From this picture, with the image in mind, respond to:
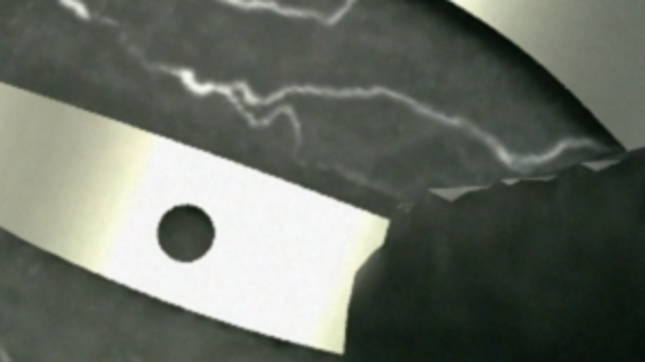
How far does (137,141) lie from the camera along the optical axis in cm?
19.3

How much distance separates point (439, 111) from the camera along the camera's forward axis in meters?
0.20

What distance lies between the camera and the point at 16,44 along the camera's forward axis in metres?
0.20

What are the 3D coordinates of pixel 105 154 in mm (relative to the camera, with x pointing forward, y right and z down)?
(193, -28, -3)

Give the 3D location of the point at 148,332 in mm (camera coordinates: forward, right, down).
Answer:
(193, -22, 19)

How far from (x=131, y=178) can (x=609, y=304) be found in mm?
155

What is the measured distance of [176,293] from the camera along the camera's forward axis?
191 millimetres

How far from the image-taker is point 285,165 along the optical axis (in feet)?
0.65

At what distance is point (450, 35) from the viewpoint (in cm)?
20.1

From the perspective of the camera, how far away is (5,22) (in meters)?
0.20

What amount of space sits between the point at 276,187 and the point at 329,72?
0.02 meters

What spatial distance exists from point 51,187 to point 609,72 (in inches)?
2.84

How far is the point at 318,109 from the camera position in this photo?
7.81 inches

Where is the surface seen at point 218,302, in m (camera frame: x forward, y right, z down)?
(0.191, -0.013, 0.015)

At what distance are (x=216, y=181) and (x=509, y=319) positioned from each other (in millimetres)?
142

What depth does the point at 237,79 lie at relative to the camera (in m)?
0.20

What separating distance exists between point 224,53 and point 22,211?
0.03 meters
